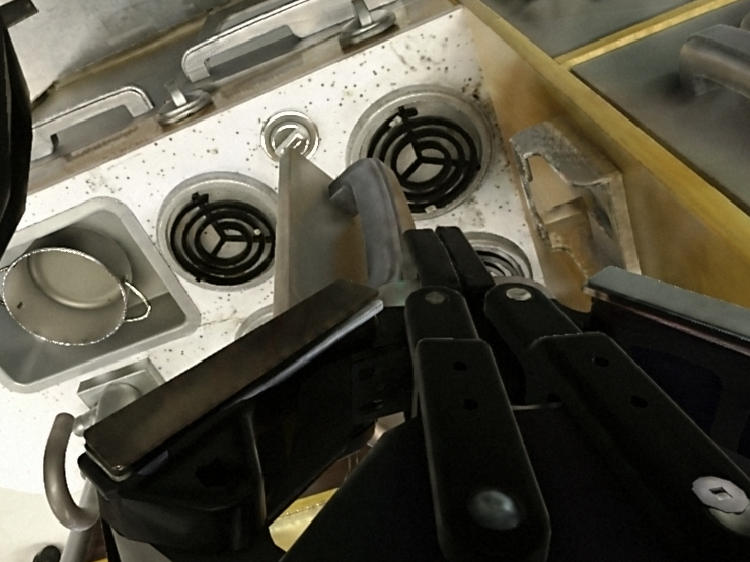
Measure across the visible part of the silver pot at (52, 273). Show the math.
Actual size: about 13.5 cm
Opposite edges: (14, 318), (127, 259)
Apparent size = sqrt((127 - 14)^2 + (318 - 259)^2) = 127 px
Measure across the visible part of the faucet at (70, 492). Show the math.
Actual size: about 9.4 cm
Opposite edges: (51, 426), (81, 530)
Apparent size = sqrt((81 - 51)^2 + (530 - 426)^2) = 108 px
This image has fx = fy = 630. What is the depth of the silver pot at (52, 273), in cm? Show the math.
Distance from the camera = focal length * actual size / apparent size = 630 * 13.5 / 127 = 67.0 cm
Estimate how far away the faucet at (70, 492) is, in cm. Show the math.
Distance from the camera = focal length * actual size / apparent size = 630 * 9.4 / 108 = 54.8 cm
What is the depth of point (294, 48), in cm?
64.4
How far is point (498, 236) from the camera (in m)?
0.637
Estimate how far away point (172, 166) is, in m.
0.591
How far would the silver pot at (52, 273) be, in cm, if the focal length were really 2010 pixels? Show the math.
Distance from the camera = focal length * actual size / apparent size = 2010 * 13.5 / 127 = 213.7 cm
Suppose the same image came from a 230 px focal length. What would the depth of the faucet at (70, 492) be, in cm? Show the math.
Distance from the camera = focal length * actual size / apparent size = 230 * 9.4 / 108 = 20.0 cm
